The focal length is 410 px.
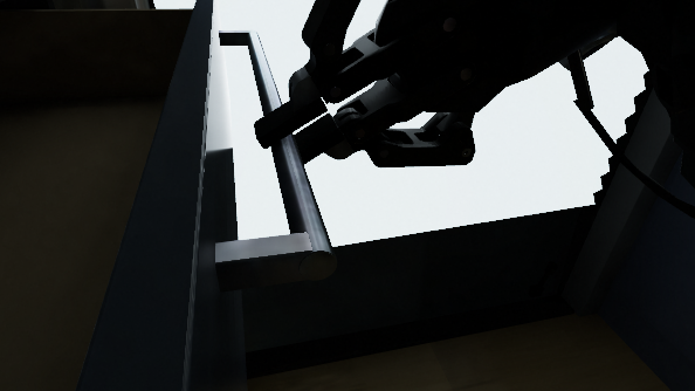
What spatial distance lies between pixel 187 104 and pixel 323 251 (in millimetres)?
83

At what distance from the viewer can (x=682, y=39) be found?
15.1cm

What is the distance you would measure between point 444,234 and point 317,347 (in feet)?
1.402

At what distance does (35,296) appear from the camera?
0.245m

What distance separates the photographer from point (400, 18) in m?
0.182

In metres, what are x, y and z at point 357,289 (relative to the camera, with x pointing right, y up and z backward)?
(0.025, -0.237, -1.046)

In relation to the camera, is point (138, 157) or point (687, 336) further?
point (687, 336)

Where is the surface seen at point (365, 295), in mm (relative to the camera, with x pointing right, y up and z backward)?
(46, -255, -1061)

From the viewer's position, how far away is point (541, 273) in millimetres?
1192

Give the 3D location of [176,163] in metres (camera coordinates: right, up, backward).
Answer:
(-0.051, 0.010, -0.122)

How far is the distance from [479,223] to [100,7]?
0.889 meters

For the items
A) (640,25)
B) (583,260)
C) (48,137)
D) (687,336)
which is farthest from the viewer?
(583,260)

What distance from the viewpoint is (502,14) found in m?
0.185

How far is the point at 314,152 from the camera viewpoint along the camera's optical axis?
205 mm

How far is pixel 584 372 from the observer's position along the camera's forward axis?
1037 mm

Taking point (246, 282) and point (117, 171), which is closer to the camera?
point (246, 282)

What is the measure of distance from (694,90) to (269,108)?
0.610 ft

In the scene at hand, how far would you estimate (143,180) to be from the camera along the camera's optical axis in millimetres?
113

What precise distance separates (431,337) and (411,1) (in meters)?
1.038

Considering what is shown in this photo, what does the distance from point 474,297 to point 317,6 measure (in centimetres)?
111.4

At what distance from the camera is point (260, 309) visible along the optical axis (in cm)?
99.6

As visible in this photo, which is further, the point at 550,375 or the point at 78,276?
the point at 550,375

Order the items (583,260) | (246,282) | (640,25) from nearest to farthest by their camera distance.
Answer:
(246,282) < (640,25) < (583,260)
